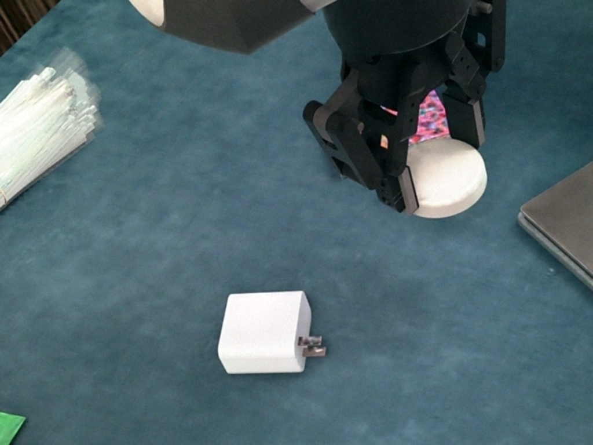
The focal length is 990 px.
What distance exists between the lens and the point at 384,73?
0.496 metres

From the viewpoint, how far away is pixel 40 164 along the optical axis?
2.697 ft

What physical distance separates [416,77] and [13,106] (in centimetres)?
43.5

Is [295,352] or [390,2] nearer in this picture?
[390,2]

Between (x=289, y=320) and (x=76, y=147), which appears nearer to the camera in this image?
(x=289, y=320)

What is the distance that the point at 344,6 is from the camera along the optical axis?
46.4cm

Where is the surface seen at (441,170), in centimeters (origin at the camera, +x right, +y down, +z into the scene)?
(8.5, -3.1, 58.3)

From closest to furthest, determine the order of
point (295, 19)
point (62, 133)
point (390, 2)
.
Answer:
point (295, 19) → point (390, 2) → point (62, 133)

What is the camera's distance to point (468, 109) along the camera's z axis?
1.866 ft

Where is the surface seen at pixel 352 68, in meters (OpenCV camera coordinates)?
(0.028, -0.077, 0.498)

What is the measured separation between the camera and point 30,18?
4.487 ft

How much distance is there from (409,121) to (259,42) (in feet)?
0.691

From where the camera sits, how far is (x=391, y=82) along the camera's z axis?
504 mm

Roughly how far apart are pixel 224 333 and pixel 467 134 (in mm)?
201

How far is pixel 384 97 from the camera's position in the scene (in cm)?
50.5

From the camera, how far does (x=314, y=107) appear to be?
498 mm
